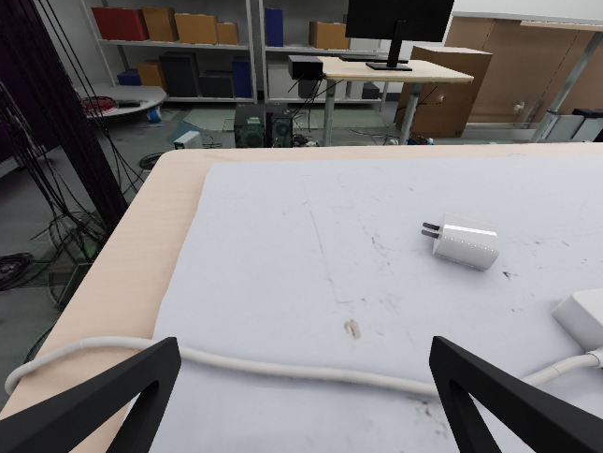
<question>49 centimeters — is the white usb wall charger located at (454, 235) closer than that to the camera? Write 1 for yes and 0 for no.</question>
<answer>1</answer>
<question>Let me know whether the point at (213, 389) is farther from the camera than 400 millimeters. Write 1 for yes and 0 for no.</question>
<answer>0</answer>
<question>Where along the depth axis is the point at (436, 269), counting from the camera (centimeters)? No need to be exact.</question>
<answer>25 centimeters.</answer>
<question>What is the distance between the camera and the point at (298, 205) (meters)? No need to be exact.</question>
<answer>0.32 meters.</answer>
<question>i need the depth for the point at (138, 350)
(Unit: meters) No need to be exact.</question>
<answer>0.20 meters.</answer>
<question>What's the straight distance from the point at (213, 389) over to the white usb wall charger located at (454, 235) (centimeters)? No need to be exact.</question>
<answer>23 centimeters.</answer>
